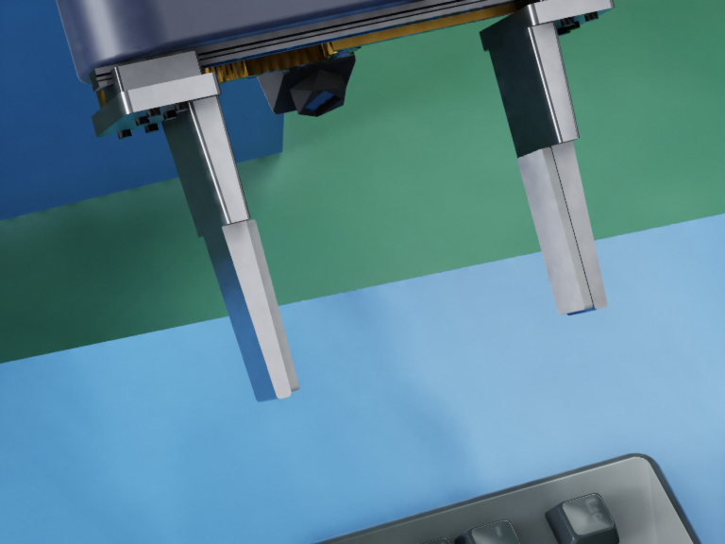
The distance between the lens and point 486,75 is 6 ft.
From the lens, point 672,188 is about 6 ft away.
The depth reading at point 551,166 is 2 ft.
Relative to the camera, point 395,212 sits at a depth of 6 ft.
